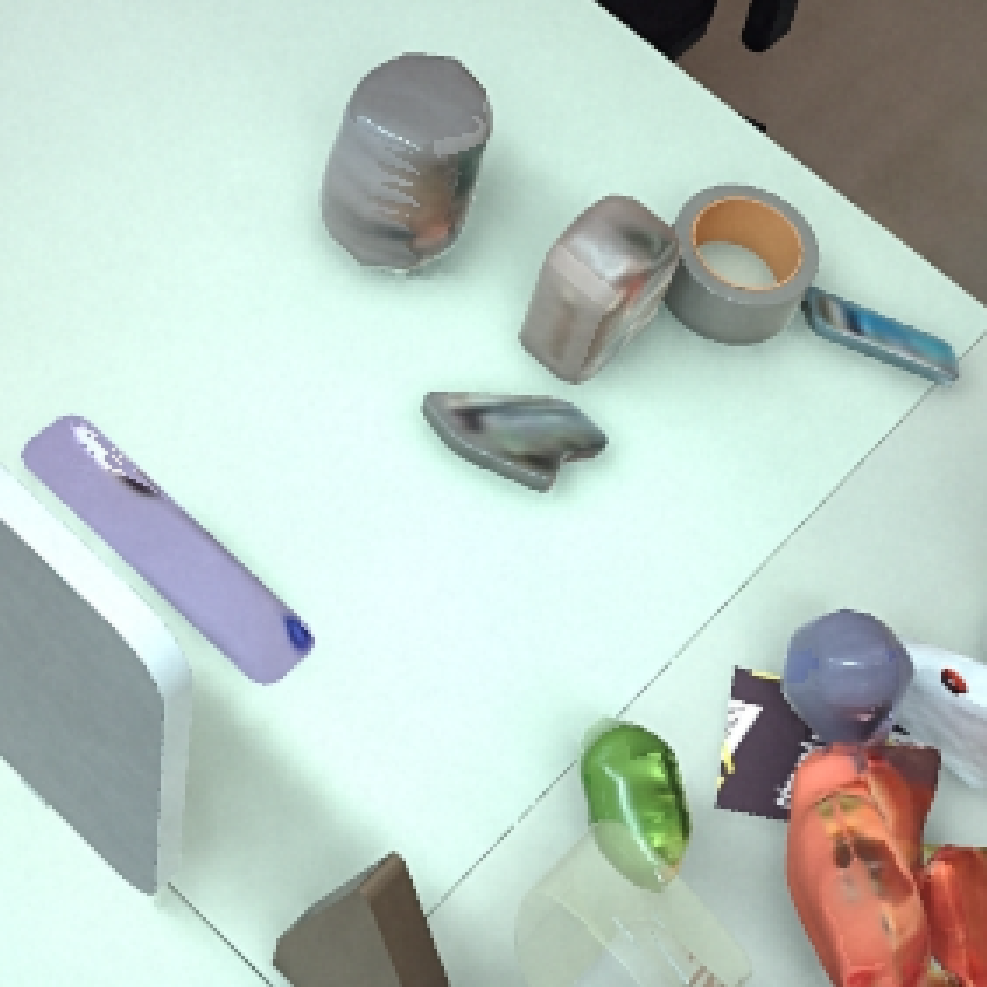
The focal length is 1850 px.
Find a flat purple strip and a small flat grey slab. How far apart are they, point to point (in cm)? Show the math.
Flat purple strip: at (183, 565), depth ≈ 110.5 cm
Small flat grey slab: at (565, 435), depth ≈ 118.7 cm
Gap across the image ≈ 24.5 cm
Depth gap = 118.7 − 110.5 = 8.2 cm
Straight-line distance = √(gap across the image² + depth gap²) = √(24.5² + 8.2²) = 25.8 cm
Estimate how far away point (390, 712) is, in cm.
109.4
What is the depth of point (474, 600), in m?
1.14
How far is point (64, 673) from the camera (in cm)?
82.2
